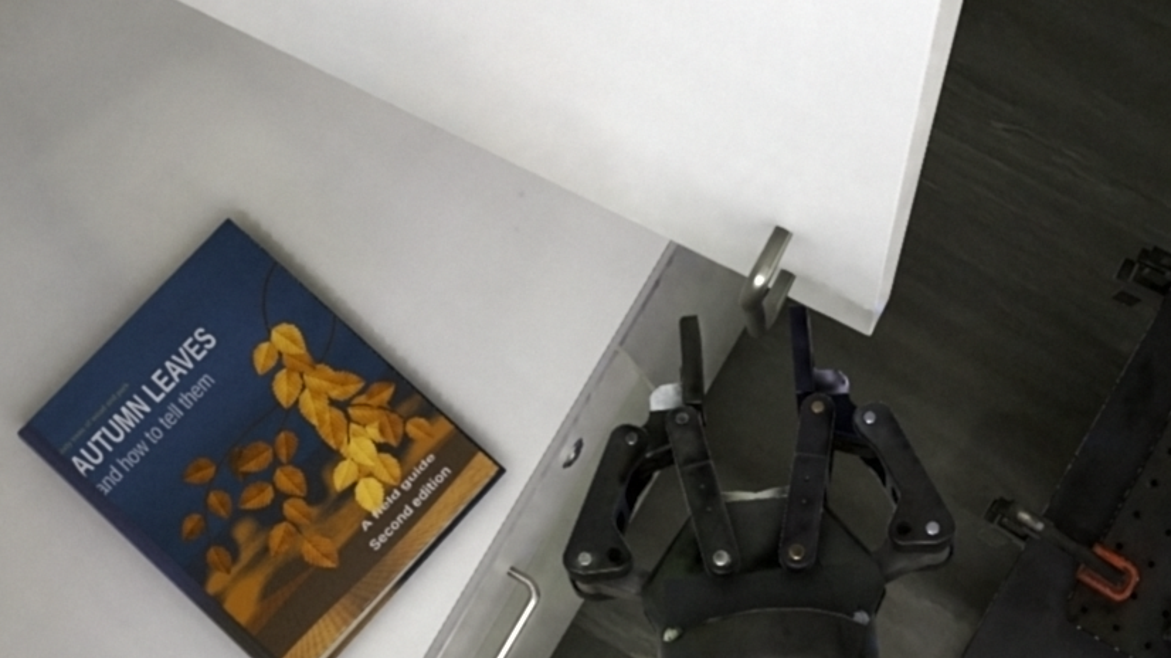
Estimate the thick book's real width, not how big it looks in the image. In cm, please. No need to be exact. -> Close to 24 cm.
